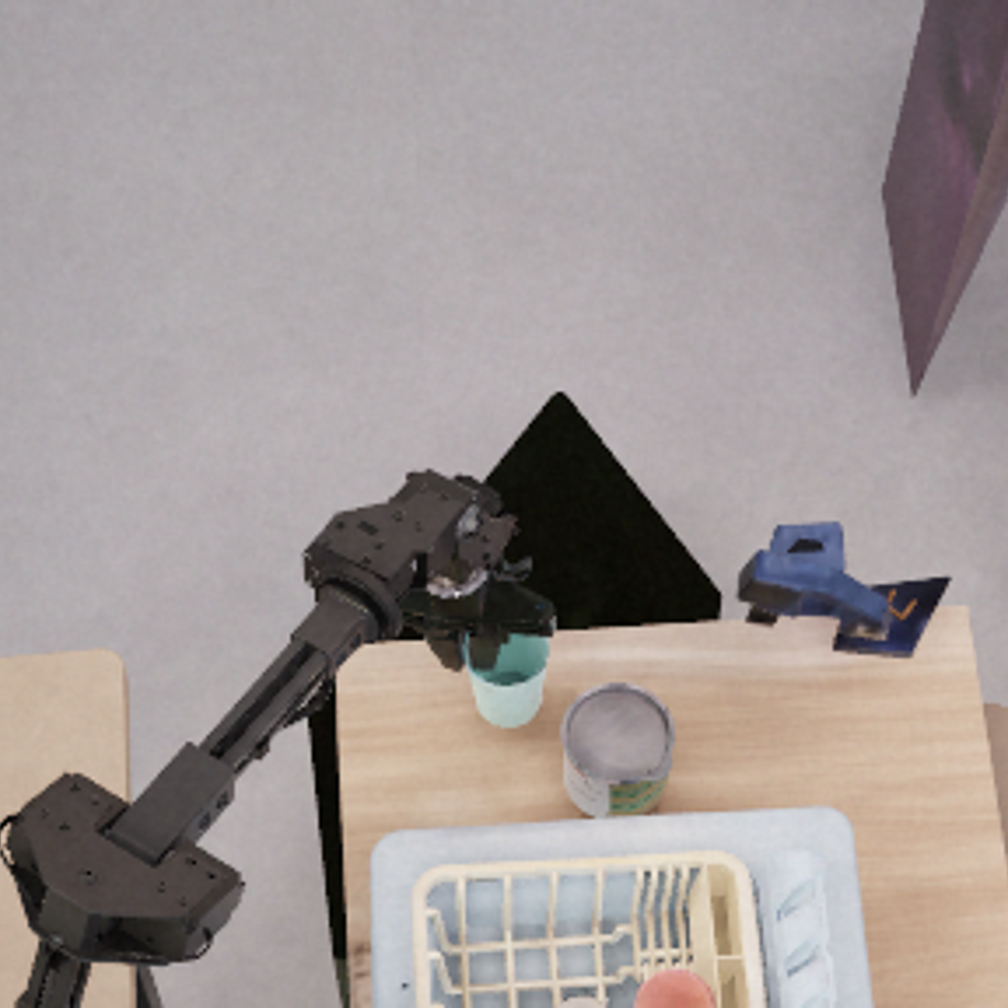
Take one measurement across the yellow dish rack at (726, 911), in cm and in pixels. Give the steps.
Actual span ≈ 18.6 cm
Opposite edges: (413, 929), (756, 929)
Apparent span = 756 - 413 = 343 px
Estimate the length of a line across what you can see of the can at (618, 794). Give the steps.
Actual span ≈ 5.7 cm
Opposite edges: (564, 781), (657, 804)
Apparent span = sqrt((657 - 564)^2 + (804 - 781)^2) = 96 px
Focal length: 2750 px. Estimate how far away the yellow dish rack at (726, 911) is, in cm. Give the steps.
Distance = focal length * actual span / apparent span = 2750 * 18.6 / 343 = 149.1 cm
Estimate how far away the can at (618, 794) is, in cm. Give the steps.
Distance = focal length * actual span / apparent span = 2750 * 5.7 / 96 = 163.3 cm
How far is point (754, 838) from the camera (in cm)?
153.9
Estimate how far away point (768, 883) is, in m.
1.526
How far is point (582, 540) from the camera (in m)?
2.293
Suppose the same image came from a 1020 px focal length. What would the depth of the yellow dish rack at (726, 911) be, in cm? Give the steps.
Distance = focal length * actual span / apparent span = 1020 * 18.6 / 343 = 55.3 cm
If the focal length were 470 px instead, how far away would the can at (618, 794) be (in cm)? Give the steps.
Distance = focal length * actual span / apparent span = 470 * 5.7 / 96 = 27.9 cm
